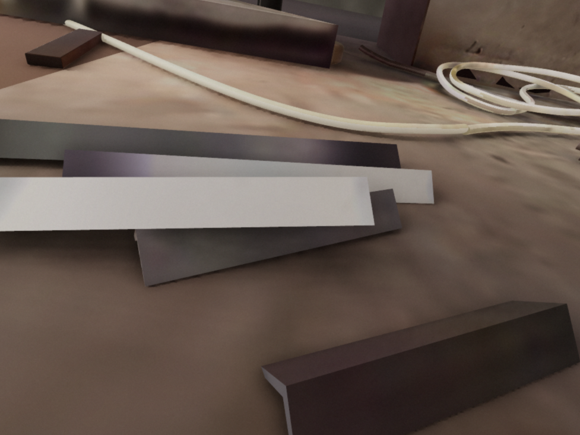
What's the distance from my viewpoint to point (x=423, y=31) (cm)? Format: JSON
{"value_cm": 62.0}
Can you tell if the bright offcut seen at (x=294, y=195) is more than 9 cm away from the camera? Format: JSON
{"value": true}
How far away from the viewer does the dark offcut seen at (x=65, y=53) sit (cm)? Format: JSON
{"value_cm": 33.5}
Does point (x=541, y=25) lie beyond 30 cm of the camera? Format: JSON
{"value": true}
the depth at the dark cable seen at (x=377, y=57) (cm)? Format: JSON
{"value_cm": 66.9}
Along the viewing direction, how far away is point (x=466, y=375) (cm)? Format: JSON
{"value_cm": 11.1}
